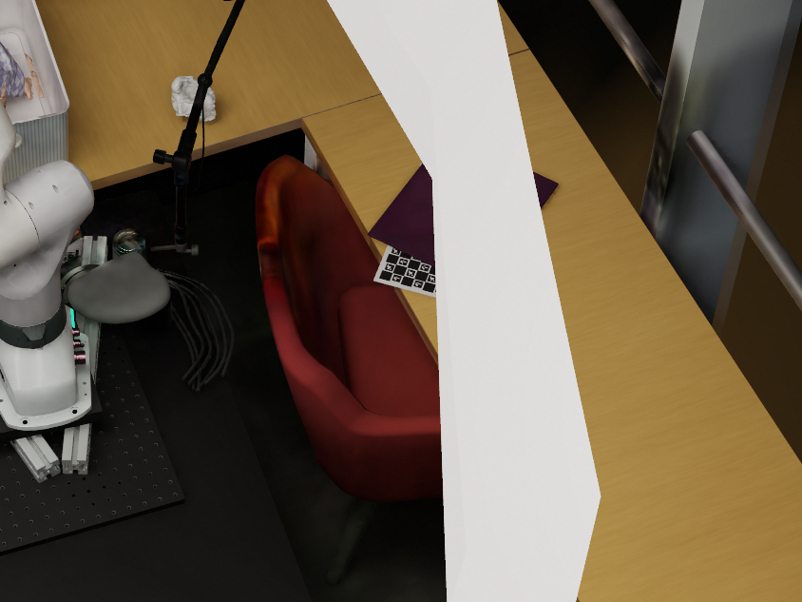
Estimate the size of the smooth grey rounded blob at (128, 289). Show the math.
True size ≈ 18.9 cm
Edge pixels: (64, 275), (170, 298)
Size in pixels = √((170 - 64)² + (298 - 275)²) = 108 px
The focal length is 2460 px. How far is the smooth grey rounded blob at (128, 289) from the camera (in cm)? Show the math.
Distance = focal length × true size / size in pixels = 2460 × 18.9 / 108 = 430.5 cm
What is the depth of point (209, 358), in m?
4.09
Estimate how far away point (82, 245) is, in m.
4.16
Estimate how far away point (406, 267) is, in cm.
426.6
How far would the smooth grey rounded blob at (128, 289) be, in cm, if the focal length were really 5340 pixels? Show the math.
Distance = focal length × true size / size in pixels = 5340 × 18.9 / 108 = 934.5 cm
